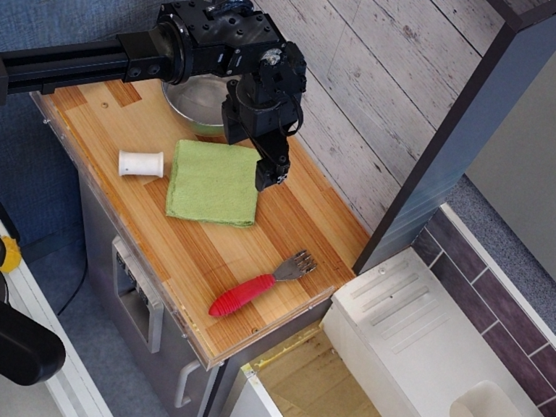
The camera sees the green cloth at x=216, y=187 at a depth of 89.9cm.
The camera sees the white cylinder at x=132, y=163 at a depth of 87.2cm.
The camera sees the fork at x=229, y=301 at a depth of 82.6cm.
